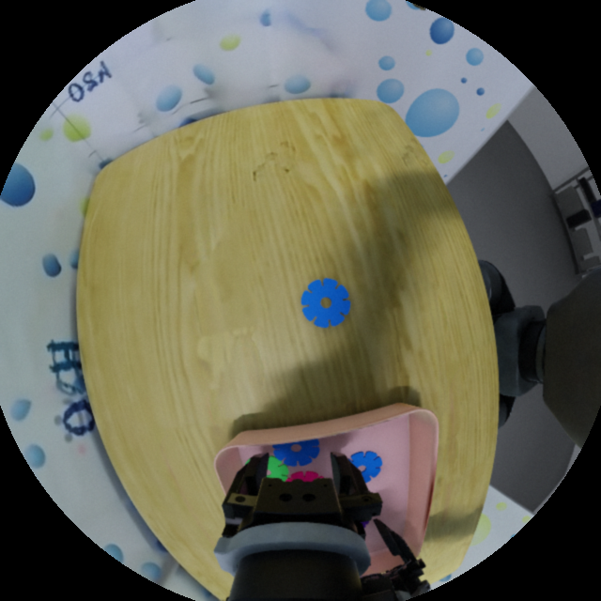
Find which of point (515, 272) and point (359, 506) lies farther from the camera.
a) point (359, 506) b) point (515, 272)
b)
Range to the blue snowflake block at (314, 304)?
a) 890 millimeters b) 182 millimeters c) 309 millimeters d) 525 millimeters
b)
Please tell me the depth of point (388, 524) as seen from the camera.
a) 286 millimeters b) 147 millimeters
b)
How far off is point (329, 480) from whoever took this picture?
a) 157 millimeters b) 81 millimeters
b)
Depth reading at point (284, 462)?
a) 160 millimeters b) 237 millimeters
a)
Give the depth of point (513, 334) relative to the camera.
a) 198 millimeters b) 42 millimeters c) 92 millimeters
a)
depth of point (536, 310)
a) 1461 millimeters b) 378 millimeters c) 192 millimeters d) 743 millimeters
c)
